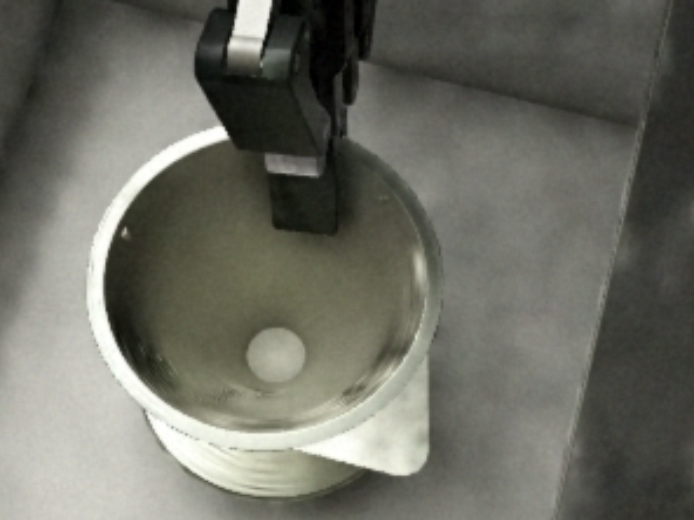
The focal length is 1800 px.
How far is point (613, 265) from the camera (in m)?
0.52
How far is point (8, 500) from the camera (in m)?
0.66
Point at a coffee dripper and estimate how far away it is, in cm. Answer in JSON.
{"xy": [209, 303], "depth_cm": 60.2}
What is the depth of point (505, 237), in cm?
70.8
